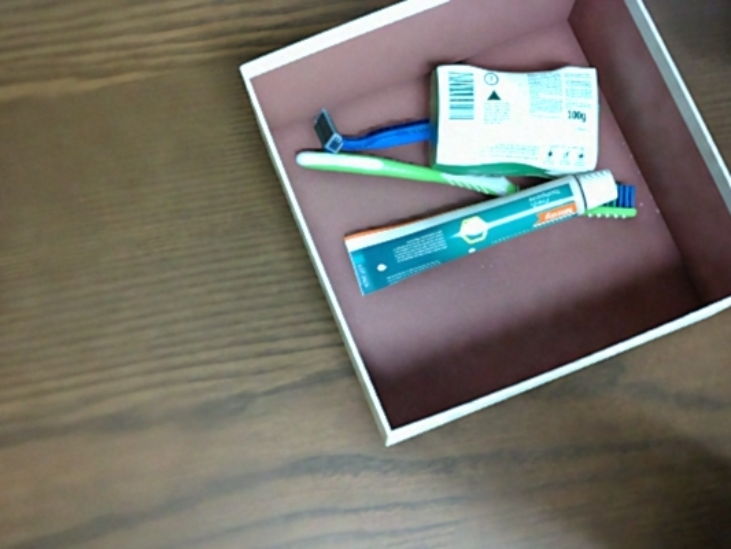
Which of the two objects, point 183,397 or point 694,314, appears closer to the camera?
point 694,314

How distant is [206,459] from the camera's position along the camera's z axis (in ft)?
1.75

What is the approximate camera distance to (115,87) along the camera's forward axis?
1.899 ft

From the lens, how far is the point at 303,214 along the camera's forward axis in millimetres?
559

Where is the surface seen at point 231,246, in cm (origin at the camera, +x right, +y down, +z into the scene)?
(-7.4, -1.6, 55.8)

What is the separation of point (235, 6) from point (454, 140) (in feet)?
0.53

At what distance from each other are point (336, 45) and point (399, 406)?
0.19 m

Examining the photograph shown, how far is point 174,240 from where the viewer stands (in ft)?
1.83

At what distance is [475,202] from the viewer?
55.9 centimetres

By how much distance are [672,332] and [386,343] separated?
0.15 metres

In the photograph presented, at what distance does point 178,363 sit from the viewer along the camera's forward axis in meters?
0.54

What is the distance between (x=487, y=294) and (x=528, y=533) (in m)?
0.13

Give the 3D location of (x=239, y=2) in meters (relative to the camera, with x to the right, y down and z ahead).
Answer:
(-0.074, -0.159, 0.590)

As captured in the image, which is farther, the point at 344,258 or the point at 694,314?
the point at 344,258

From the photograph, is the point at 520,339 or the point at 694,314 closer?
the point at 694,314

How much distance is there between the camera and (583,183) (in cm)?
52.8

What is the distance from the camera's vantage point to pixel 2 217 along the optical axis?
563mm
